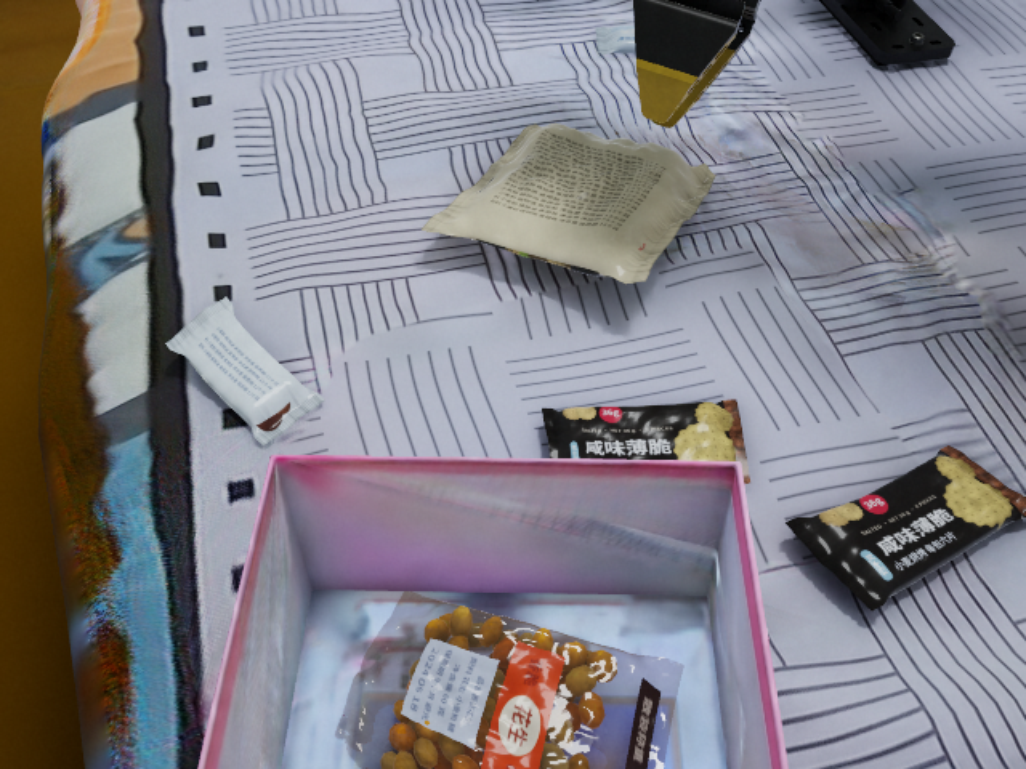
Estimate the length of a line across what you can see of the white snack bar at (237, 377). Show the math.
Real size ~ 3.9 cm
Edges: (219, 395), (265, 352)
Size in pixels = sqrt((265 - 219)**2 + (395 - 352)**2) = 63 px
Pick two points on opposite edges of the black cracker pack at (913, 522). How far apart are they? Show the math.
Real size ~ 5.5 cm
Edges: (888, 482), (941, 566)
Size in pixels = sqrt((941 - 888)**2 + (566 - 482)**2) = 99 px
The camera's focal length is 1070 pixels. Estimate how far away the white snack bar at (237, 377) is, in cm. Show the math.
Depth = focal length * real size / size in pixels = 1070 * 3.9 / 63 = 66.2 cm
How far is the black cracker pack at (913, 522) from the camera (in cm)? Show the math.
Depth = focal length * real size / size in pixels = 1070 * 5.5 / 99 = 59.4 cm
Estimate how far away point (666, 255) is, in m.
0.732
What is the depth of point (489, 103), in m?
0.839
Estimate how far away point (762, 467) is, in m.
0.607
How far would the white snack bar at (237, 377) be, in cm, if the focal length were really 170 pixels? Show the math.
Depth = focal length * real size / size in pixels = 170 * 3.9 / 63 = 10.5 cm
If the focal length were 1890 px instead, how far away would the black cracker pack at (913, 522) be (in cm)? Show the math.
Depth = focal length * real size / size in pixels = 1890 * 5.5 / 99 = 105.0 cm
